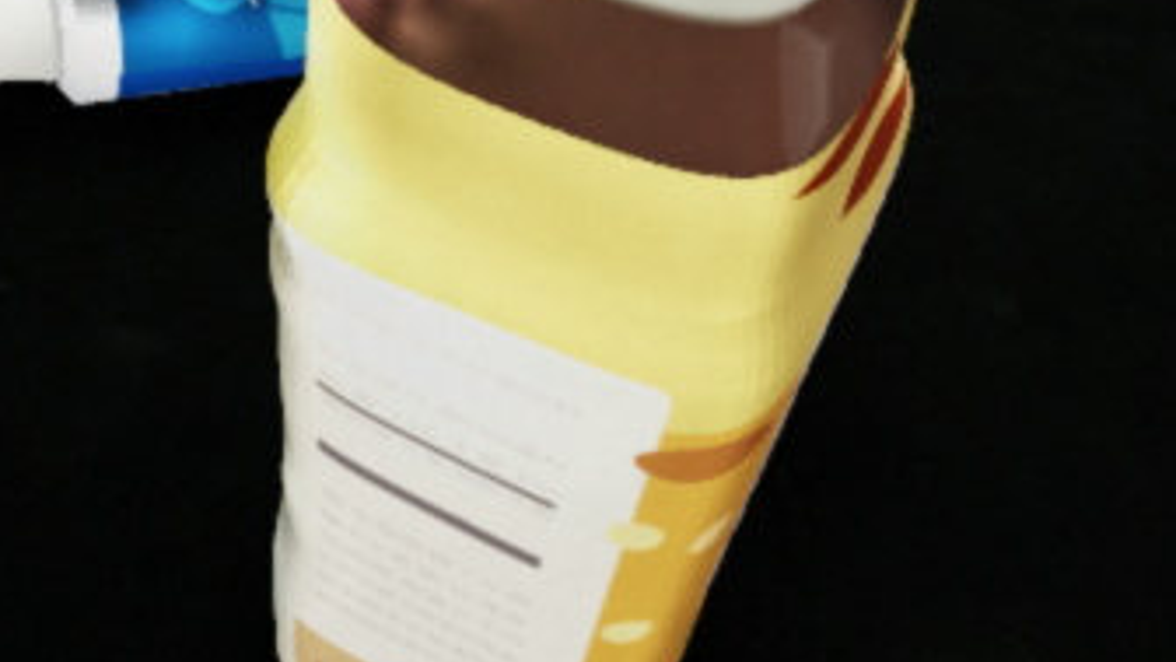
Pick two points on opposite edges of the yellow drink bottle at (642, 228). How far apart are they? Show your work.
True span ≈ 5.7 cm
Edge pixels: (273, 134), (846, 281)
Apparent span = √((846 - 273)² + (281 - 134)²) = 592 px
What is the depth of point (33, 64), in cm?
28.6
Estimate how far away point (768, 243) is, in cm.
13.7
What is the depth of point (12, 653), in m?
0.237
